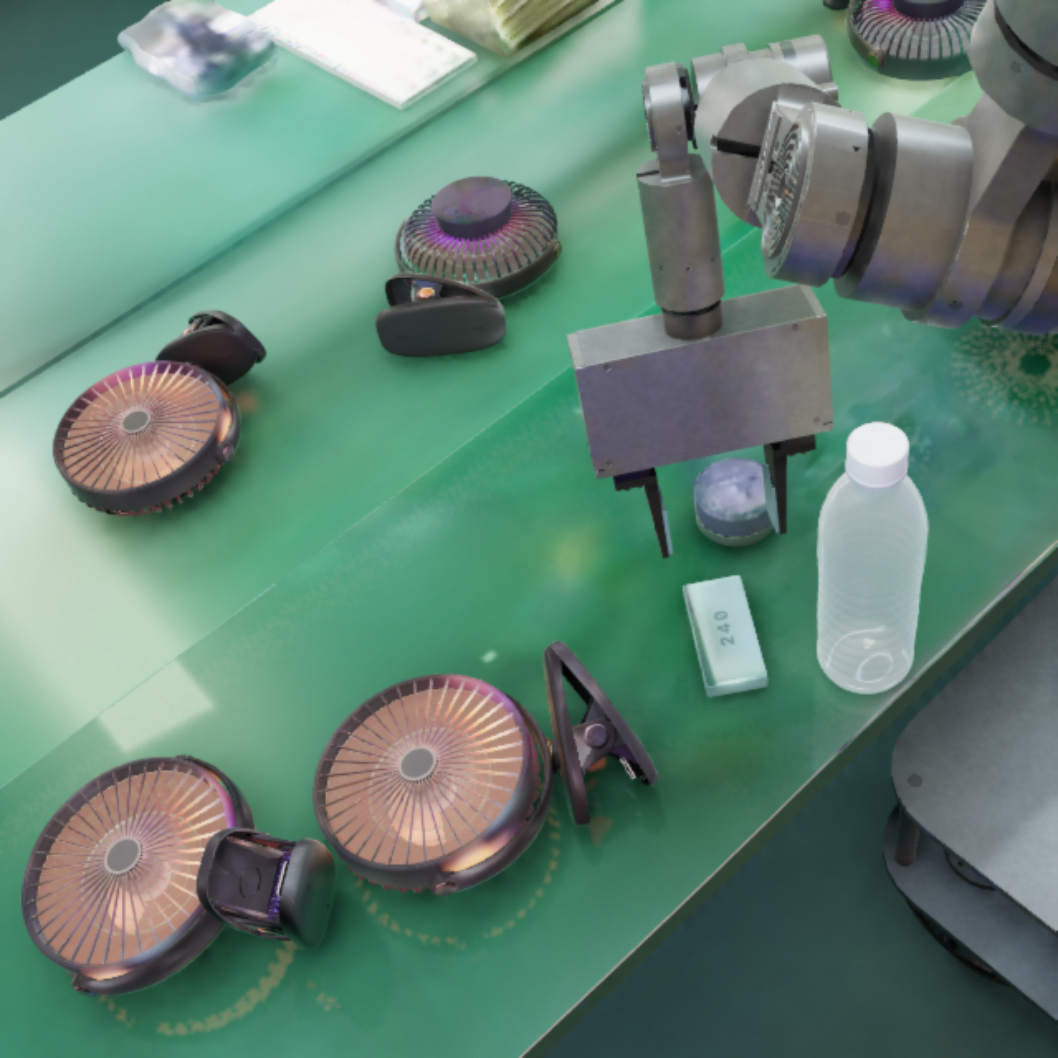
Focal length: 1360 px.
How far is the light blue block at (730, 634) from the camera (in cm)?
95.0
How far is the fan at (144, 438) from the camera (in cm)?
114.8
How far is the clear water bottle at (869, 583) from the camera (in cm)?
84.0
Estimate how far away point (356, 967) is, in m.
0.868
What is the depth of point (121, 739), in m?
1.005
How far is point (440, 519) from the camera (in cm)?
108.9
